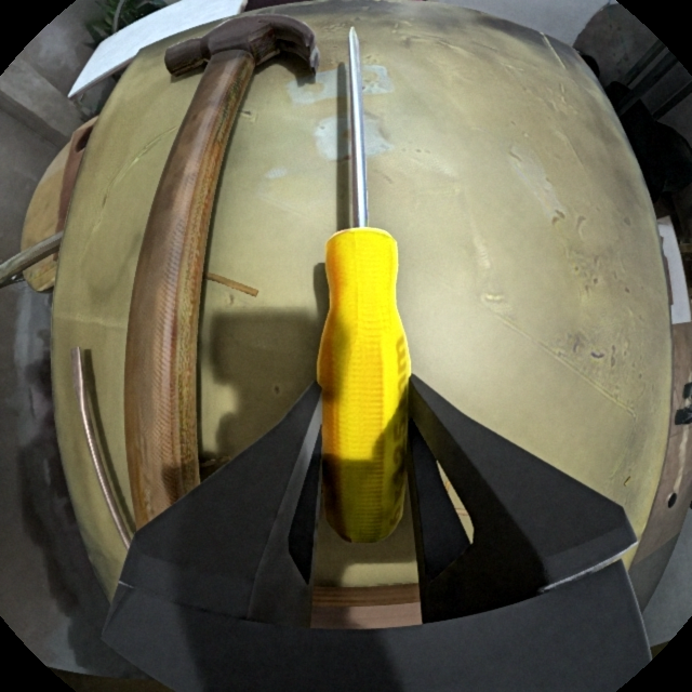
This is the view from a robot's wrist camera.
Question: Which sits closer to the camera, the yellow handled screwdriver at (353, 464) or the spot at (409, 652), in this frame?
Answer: the spot at (409, 652)

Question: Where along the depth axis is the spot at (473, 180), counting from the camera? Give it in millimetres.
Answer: ~122 mm

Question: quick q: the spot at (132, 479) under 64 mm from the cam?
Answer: no

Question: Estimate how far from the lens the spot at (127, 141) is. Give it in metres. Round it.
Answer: ~0.13 m

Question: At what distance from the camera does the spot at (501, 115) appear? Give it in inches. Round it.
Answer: ~5 in

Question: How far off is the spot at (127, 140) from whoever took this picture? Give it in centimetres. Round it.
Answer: ~13 cm

